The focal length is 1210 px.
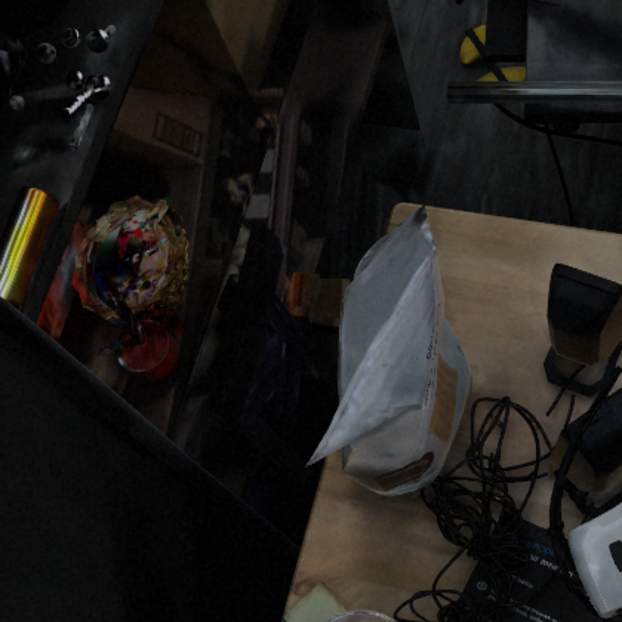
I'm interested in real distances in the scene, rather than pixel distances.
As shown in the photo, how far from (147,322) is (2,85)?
0.39 metres

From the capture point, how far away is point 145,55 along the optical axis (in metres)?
1.59

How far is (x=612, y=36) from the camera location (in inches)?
55.08

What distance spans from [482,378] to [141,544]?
48.1cm

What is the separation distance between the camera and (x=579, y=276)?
1014mm

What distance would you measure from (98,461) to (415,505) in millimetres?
355

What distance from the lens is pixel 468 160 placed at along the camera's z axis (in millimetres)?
2441

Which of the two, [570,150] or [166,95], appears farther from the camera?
[570,150]

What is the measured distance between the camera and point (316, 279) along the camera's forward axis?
1.80 m

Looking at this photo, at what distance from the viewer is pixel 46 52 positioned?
1.19m

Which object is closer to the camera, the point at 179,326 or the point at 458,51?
the point at 179,326

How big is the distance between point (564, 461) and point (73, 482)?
0.54 meters

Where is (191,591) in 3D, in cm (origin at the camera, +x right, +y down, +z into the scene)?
(-15.5, 36.7, 159.3)

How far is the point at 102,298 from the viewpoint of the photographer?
1508 mm

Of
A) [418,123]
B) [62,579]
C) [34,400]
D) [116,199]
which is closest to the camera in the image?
[34,400]

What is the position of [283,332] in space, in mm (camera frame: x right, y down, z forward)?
(-38, 30, 1697)

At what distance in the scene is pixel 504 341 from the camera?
1187mm
